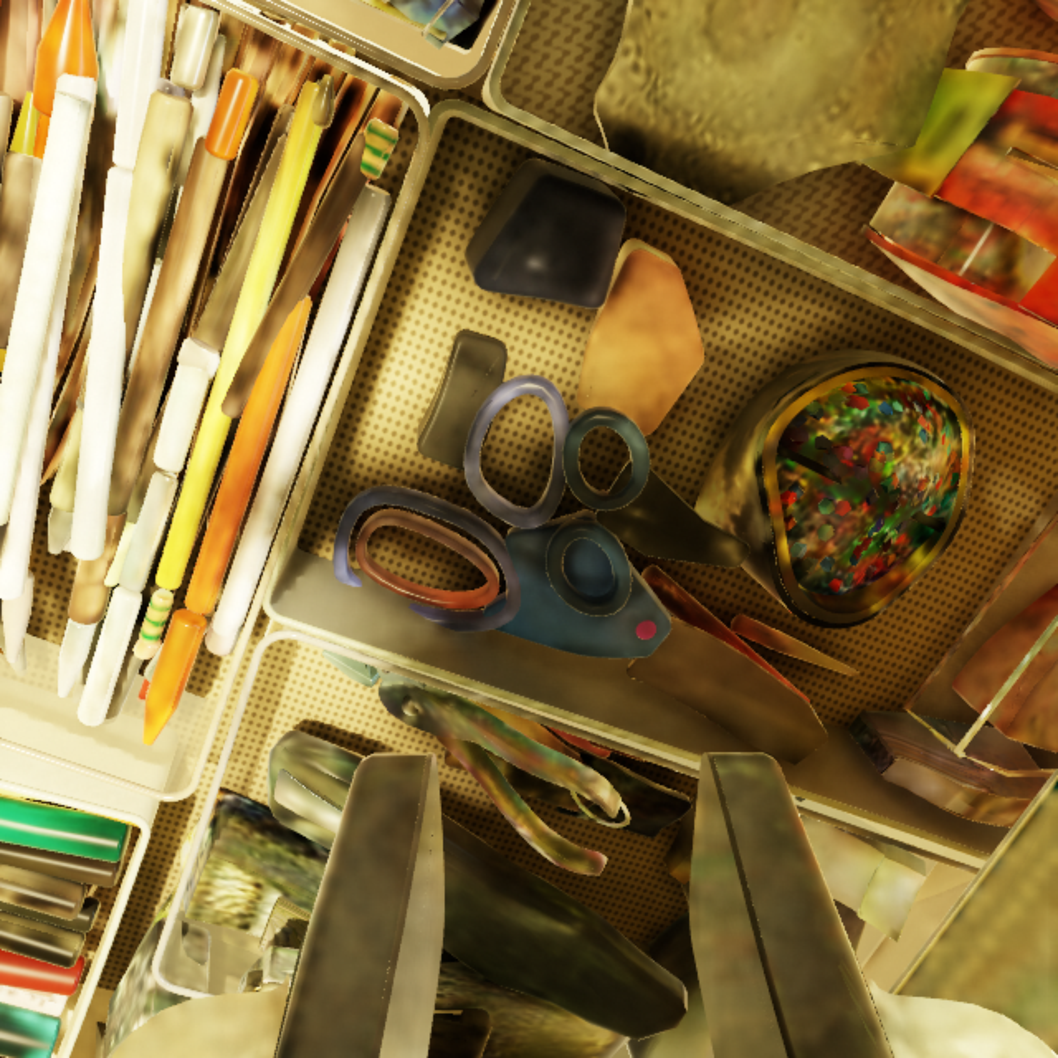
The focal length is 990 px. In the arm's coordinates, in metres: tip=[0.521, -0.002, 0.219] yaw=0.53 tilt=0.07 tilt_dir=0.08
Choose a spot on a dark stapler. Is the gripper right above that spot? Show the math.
Dark stapler: pixel (501, 898)
Where the gripper would land: (490, 326)
Gap right in the picture ≈ -0.001 m
Gap up in the picture ≈ -0.187 m
Picture right, in the arm's axes = (cos(yaw), sin(yaw)) = (cos(0.53), sin(0.53)) = (0.863, 0.506)
Picture up, in the arm's axes = (-sin(yaw), cos(yaw)) = (-0.506, 0.863)
Move = gap right × picture right + gap up × picture up = -0.001 × (0.863, 0.506) + (-0.187) × (-0.506, 0.863) = (0.094, -0.162) m
Goal = tip + move = (0.521, -0.002) + (0.094, -0.162) = (0.615, -0.164) m
Length of the move = √(0.094² + (-0.162)²) = 0.187 m
Lined up (within 0.02 m)? 0.187 ≥ 0.02, so no
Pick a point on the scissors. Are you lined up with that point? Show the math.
Scissors: pixel (683, 652)
Where the gripper would land: (490, 326)
Gap right in the picture ≈ 0.062 m
Gap up in the picture ≈ -0.104 m
Picture right, in the arm's axes = (cos(yaw), sin(yaw)) = (cos(0.53), sin(0.53)) = (0.863, 0.506)
Picture up, in the arm's axes = (-sin(yaw), cos(yaw)) = (-0.506, 0.863)
Move = gap right × picture right + gap up × picture up = 0.062 × (0.863, 0.506) + (-0.104) × (-0.506, 0.863) = (0.106, -0.058) m
Goal = tip + move = (0.521, -0.002) + (0.106, -0.058) = (0.627, -0.060) m
Length of the move = √(0.106² + (-0.058)²) = 0.121 m
Lined up (within 0.02 m)? 0.121 ≥ 0.02, so no
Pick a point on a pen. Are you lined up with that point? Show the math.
Pen: pixel (12, 386)
Where the gripper would land: (490, 326)
Gap right in the picture ≈ -0.127 m
Gap up in the picture ≈ -0.005 m
Picture right, in the arm's axes = (cos(yaw), sin(yaw)) = (cos(0.53), sin(0.53)) = (0.863, 0.506)
Picture up, in the arm's axes = (-sin(yaw), cos(yaw)) = (-0.506, 0.863)
Move = gap right × picture right + gap up × picture up = -0.127 × (0.863, 0.506) + (-0.005) × (-0.506, 0.863) = (-0.107, -0.069) m
Goal = tip + move = (0.521, -0.002) + (-0.107, -0.069) = (0.414, -0.071) m
Length of the move = √((-0.107)² + (-0.069)²) = 0.127 m
Lined up (within 0.02 m)? 0.127 ≥ 0.02, so no
